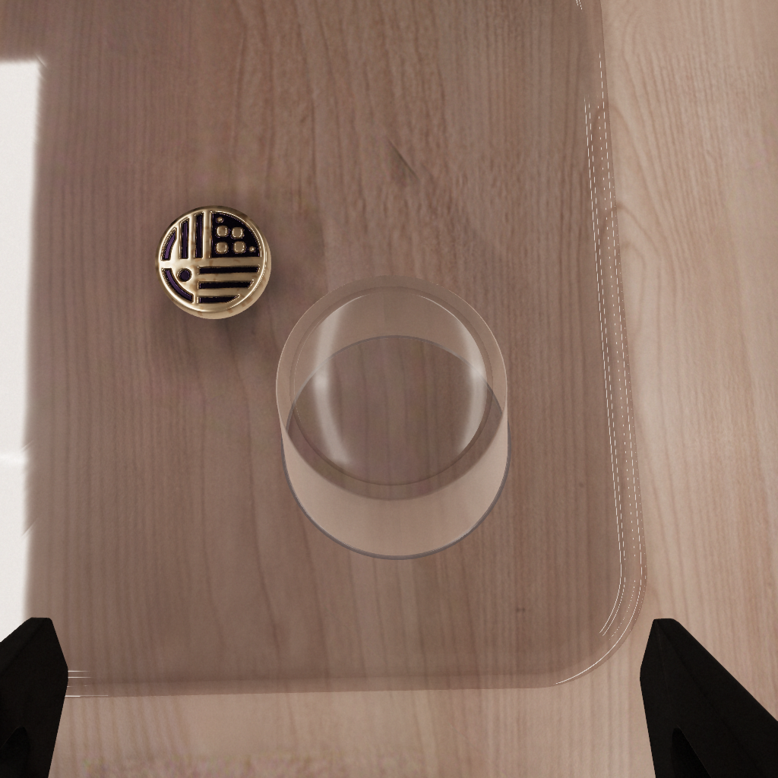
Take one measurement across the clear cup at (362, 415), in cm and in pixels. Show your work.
Physical span ≈ 4.5 cm
Edges: (279, 415), (507, 415)
Span in the image = 507 − 279 = 228 px
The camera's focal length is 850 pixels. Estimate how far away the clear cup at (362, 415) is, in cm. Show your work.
Distance from the camera = focal length × physical span / span in the image = 850 × 4.5 / 228 = 16.8 cm
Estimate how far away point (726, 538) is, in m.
0.258
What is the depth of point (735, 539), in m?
0.258
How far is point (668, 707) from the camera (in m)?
0.118
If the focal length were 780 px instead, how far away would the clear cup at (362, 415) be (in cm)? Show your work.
Distance from the camera = focal length × physical span / span in the image = 780 × 4.5 / 228 = 15.4 cm
